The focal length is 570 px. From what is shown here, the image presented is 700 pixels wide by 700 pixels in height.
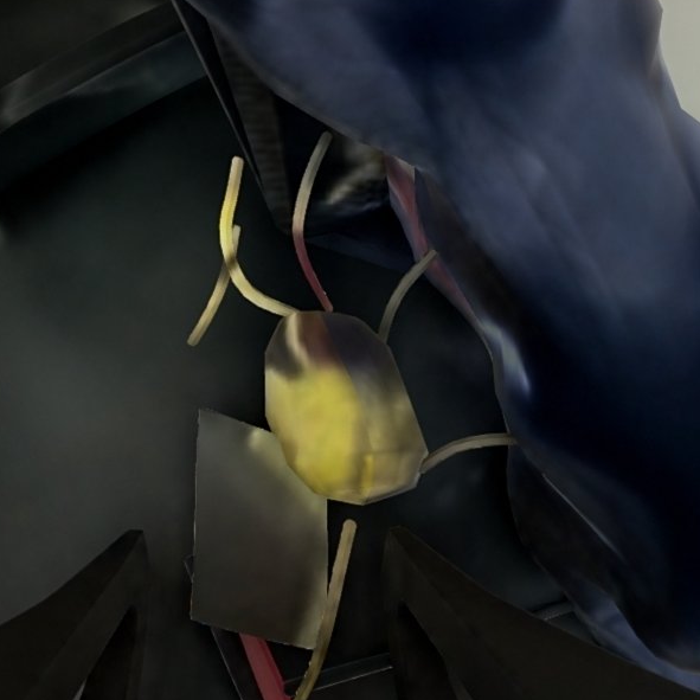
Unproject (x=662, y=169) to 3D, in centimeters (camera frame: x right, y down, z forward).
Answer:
(3.9, -2.1, 6.1)

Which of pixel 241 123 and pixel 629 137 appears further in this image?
pixel 241 123

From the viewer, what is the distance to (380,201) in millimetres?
164

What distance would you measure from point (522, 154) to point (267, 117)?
2.68 inches

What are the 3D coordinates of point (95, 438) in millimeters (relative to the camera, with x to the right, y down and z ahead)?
(-64, 23, 132)

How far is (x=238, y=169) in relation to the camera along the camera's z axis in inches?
3.77

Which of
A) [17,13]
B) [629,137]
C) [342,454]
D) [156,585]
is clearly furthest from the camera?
[17,13]

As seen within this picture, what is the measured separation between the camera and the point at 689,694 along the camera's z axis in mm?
45

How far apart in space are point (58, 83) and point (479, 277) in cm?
9.7

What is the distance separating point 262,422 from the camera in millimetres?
140

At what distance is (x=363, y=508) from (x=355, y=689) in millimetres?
45

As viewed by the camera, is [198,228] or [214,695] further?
[198,228]

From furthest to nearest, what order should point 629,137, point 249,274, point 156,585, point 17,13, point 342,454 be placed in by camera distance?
point 17,13 → point 249,274 → point 156,585 → point 342,454 → point 629,137

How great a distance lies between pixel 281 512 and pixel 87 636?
0.046 metres

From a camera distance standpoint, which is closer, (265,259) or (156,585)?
(156,585)

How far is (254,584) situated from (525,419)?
0.055m

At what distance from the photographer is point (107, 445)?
0.131 meters

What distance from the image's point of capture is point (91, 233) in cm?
15.4

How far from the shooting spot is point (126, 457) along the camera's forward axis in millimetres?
131

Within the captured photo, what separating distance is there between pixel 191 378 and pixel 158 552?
4.5cm

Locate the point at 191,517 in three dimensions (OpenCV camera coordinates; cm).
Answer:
(-3.7, 4.1, 12.8)

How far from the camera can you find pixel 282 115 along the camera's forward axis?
0.350 feet

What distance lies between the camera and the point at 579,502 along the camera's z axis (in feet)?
0.270
